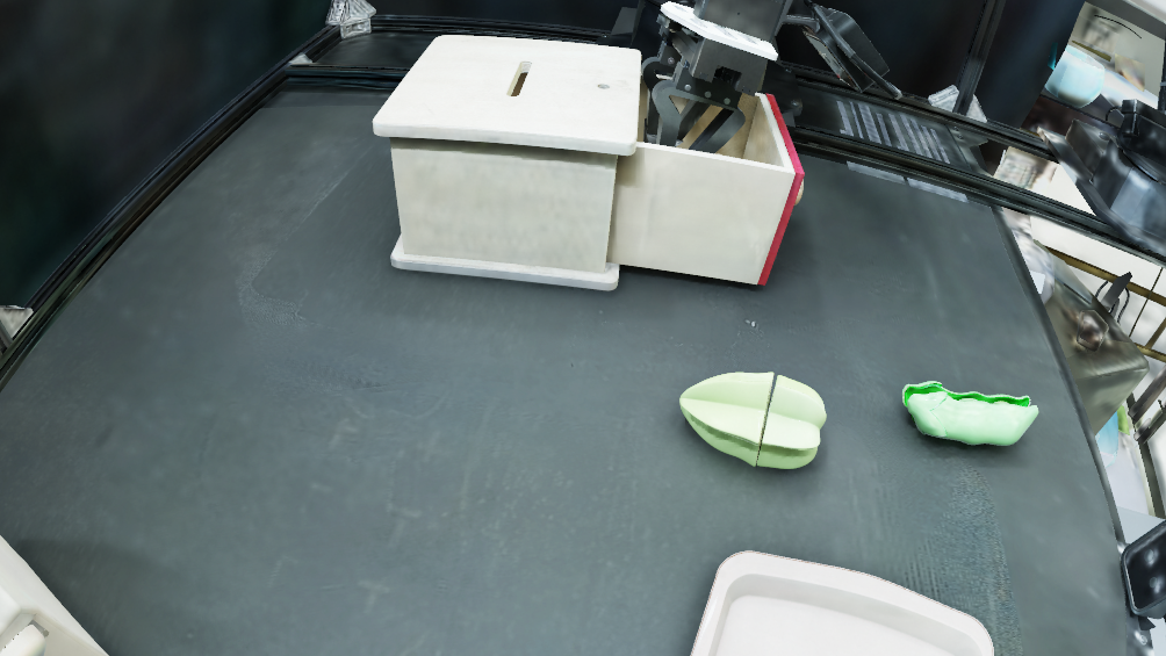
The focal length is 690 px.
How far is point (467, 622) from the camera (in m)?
0.292
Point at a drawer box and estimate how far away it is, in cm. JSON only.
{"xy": [511, 112], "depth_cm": 36.7}
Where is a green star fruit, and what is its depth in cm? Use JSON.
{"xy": [786, 446], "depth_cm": 32.3}
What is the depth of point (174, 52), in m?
0.485
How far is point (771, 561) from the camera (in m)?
0.303
